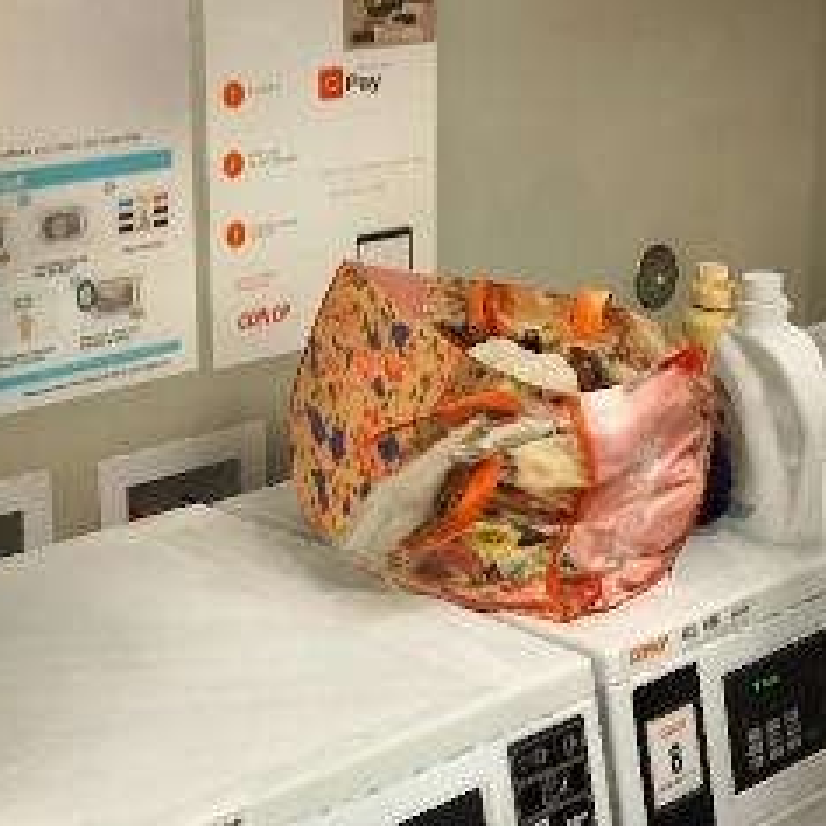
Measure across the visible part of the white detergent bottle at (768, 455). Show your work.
Real size ≈ 27.2 cm
Opposite edges: (768, 305), (768, 542)
Size in the image = 542 - 305 = 237 px
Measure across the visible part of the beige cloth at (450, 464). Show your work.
Real size ≈ 25.0 cm
Opposite edges: (335, 549), (522, 413)
Size in the image = √((522 - 335)² + (549 - 413)²) = 231 px
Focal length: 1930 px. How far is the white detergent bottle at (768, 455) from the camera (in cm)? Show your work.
Distance from the camera = focal length · real size / size in the image = 1930 · 27.2 / 237 = 221.5 cm
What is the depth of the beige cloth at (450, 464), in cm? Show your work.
Distance from the camera = focal length · real size / size in the image = 1930 · 25.0 / 231 = 208.9 cm
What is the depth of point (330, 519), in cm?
215.4
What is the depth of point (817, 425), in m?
2.165
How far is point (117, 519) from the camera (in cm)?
249.3
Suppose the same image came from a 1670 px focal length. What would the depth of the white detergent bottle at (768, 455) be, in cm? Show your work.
Distance from the camera = focal length · real size / size in the image = 1670 · 27.2 / 237 = 191.7 cm
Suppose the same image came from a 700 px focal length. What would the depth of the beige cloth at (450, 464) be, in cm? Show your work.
Distance from the camera = focal length · real size / size in the image = 700 · 25.0 / 231 = 75.8 cm
